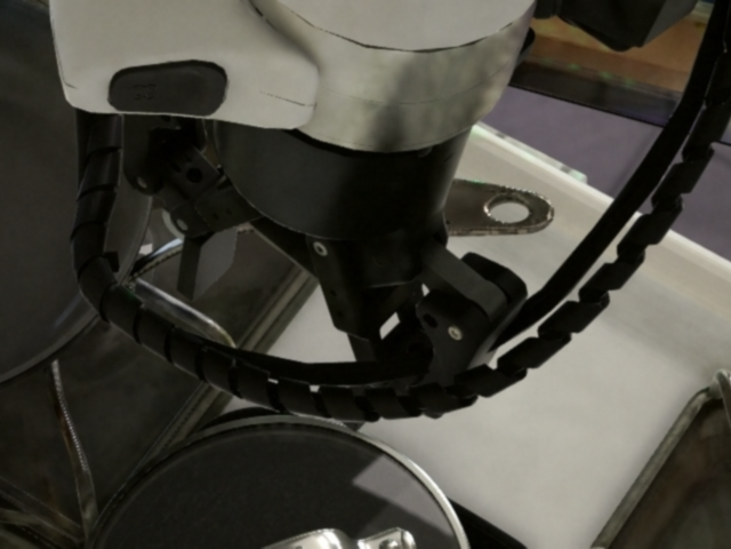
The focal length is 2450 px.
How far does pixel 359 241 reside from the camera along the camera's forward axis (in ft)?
2.418

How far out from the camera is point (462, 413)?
3.512 ft

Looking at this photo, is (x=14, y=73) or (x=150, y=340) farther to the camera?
(x=14, y=73)

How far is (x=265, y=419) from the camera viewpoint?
1.048 m

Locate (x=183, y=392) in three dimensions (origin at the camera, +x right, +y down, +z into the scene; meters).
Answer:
(-0.082, 0.053, 1.100)

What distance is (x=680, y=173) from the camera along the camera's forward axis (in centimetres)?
72.5

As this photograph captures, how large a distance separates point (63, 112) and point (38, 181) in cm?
3.4

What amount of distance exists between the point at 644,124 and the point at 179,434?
3.949ft

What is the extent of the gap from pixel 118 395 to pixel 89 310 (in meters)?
0.072

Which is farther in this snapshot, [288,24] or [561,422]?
[561,422]

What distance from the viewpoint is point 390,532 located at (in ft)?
3.327

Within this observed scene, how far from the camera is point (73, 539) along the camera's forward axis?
41.33 inches

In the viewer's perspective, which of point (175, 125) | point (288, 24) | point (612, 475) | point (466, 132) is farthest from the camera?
point (612, 475)

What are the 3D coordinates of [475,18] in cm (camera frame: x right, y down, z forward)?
(2.8, -6.5, 62.2)

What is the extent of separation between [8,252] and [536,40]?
355 mm

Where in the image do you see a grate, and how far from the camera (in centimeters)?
(83,499), 102.2 centimeters

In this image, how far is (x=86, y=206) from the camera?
2.623 ft

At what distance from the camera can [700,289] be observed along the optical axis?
107.9cm
